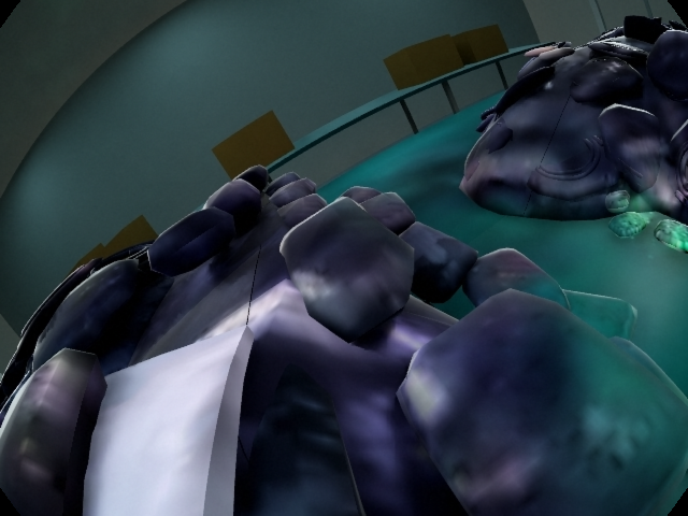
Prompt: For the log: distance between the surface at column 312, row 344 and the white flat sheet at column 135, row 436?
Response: around 49 mm

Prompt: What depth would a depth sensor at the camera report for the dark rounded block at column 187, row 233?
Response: around 121 mm

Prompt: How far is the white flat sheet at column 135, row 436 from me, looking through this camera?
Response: around 36 mm

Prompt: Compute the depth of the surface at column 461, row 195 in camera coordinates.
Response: around 338 mm

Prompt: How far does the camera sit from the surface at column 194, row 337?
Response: around 96 mm

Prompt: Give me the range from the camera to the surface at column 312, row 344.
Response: around 73 mm

